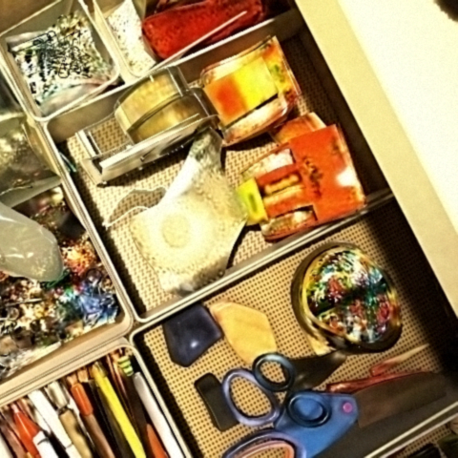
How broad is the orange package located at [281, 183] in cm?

Approximately 7.9cm.

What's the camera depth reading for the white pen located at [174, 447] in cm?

38.7cm, roughly.

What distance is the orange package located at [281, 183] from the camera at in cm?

37.5cm, roughly.

